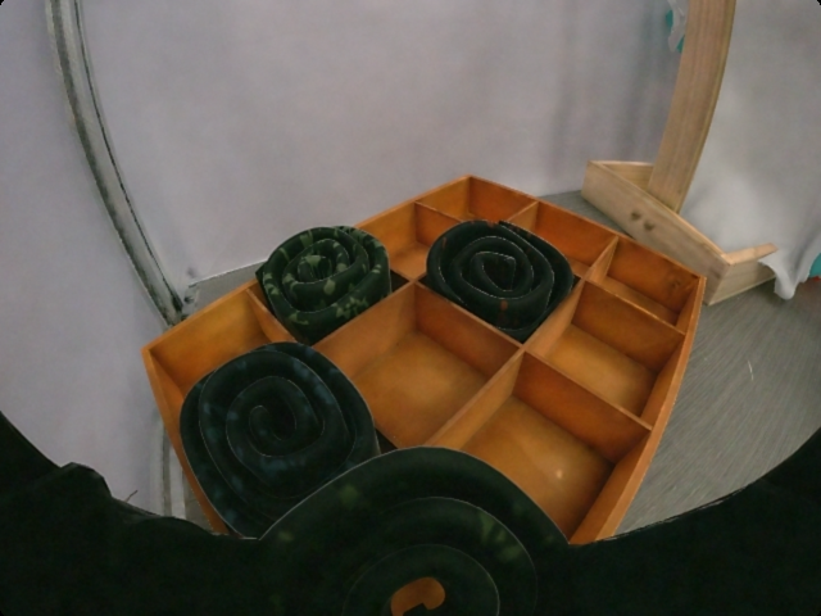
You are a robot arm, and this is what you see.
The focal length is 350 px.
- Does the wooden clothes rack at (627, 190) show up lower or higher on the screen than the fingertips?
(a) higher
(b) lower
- a
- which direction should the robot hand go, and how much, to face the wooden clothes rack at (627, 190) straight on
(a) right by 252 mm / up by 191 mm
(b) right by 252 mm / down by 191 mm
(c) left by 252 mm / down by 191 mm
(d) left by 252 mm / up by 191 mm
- a
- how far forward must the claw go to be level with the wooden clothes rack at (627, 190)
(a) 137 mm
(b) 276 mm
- b
